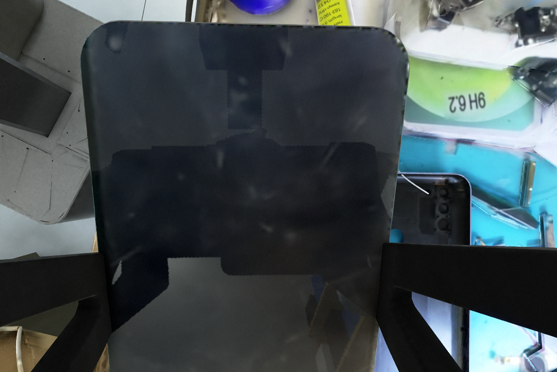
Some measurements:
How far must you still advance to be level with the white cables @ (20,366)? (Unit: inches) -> 5.3
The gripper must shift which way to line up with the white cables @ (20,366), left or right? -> left
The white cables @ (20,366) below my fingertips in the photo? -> yes
